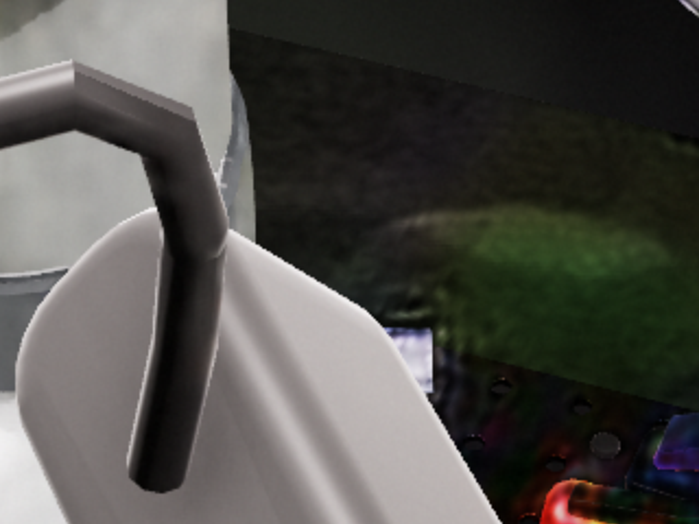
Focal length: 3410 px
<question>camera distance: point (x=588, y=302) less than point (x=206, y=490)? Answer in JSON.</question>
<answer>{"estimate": false}</answer>
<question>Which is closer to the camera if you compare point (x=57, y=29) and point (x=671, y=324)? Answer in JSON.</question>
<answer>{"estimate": "point (x=57, y=29)"}</answer>
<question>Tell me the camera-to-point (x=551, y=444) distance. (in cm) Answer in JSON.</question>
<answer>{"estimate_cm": 101.0}</answer>
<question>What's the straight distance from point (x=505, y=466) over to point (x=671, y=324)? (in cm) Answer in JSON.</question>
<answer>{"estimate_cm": 9.4}</answer>
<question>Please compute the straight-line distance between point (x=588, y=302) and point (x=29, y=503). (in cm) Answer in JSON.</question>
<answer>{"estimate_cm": 27.8}</answer>
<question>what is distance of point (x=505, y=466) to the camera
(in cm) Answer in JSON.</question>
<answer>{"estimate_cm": 100.3}</answer>
